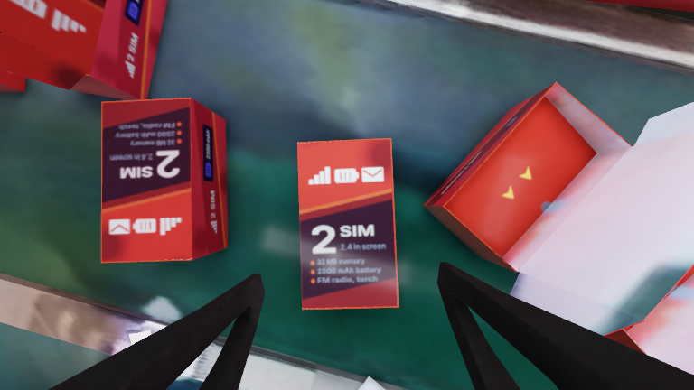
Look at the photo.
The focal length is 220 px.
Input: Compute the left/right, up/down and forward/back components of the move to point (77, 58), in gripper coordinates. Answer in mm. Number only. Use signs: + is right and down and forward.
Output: (-228, -117, 127)
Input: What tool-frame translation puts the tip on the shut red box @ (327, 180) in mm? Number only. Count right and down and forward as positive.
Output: (-18, -22, 88)
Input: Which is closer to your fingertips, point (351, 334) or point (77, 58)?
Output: point (351, 334)
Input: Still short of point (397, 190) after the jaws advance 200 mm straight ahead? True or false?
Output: false
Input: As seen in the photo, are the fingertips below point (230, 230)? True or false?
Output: true
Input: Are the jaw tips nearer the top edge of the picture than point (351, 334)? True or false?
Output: true
